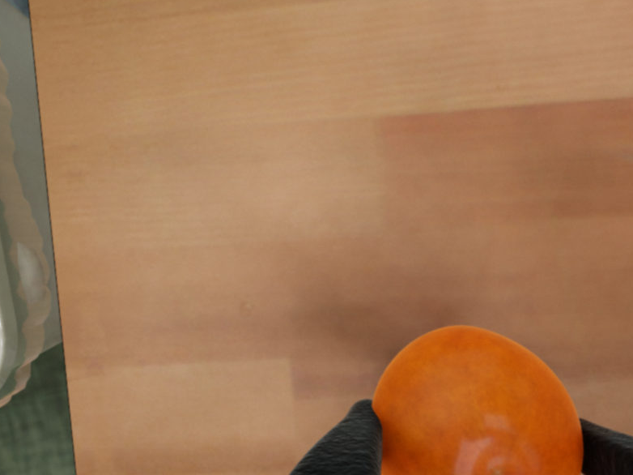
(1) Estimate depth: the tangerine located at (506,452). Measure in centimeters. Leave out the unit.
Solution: 11.7
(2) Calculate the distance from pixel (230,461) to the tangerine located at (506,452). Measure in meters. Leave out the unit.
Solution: 0.124
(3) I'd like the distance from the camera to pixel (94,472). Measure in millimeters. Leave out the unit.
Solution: 211
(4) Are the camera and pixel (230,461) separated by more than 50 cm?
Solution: Nope.
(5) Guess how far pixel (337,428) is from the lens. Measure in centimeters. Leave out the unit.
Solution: 12.6
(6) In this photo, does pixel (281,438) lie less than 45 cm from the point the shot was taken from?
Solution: Yep.
